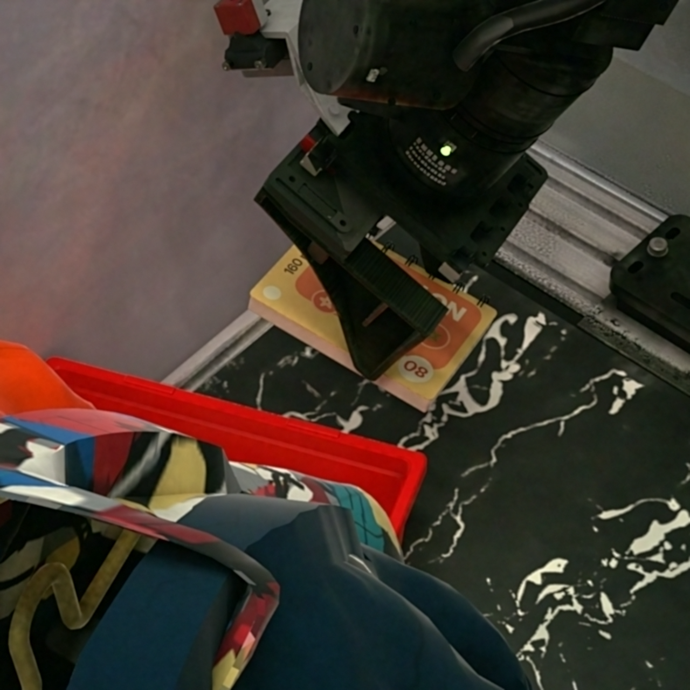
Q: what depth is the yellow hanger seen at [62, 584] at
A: 39.2 cm
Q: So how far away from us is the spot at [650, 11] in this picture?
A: 62.5 cm
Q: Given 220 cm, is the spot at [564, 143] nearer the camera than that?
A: yes
